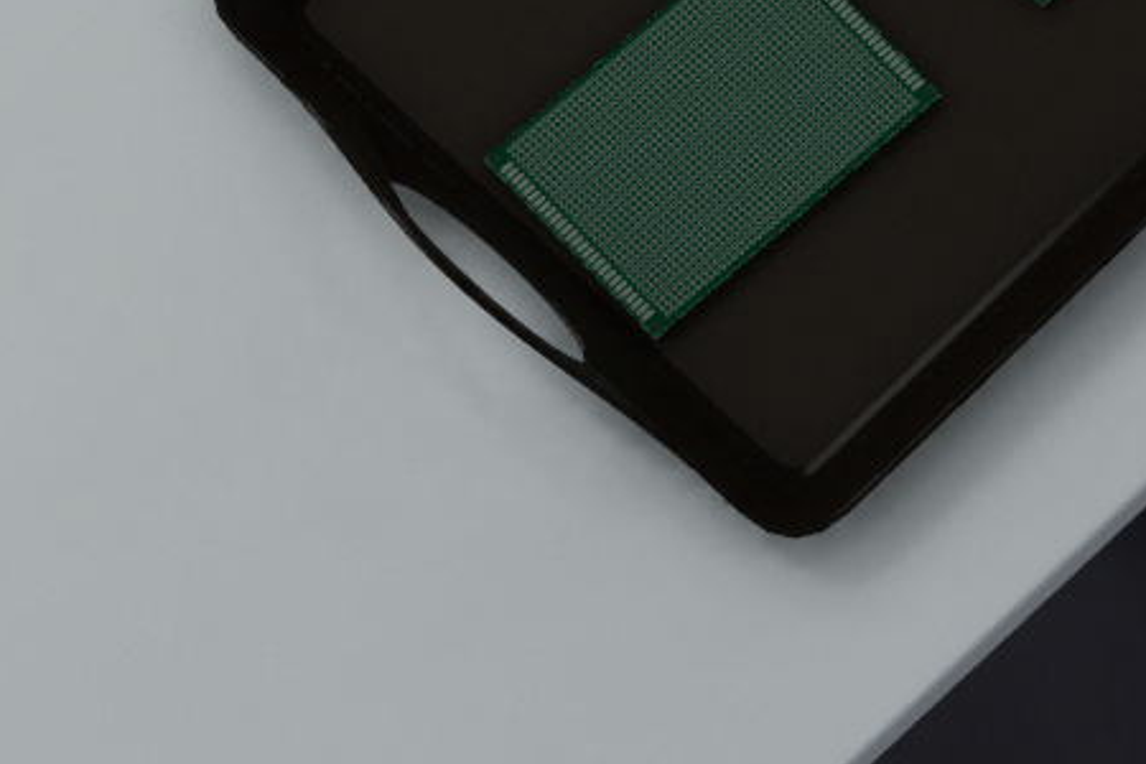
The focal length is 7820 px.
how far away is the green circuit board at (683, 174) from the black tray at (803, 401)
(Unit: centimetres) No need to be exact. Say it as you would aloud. Eight centimetres.
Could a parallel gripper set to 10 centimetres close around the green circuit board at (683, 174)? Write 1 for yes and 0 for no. 1
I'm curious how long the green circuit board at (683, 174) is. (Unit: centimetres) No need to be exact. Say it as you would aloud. Twelve centimetres.
